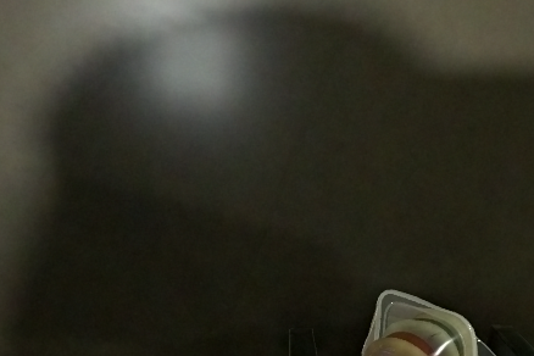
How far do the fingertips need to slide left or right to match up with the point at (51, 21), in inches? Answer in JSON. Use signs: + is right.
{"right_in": -3.8}
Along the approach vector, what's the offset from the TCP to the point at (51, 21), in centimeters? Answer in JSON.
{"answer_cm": 0.8}
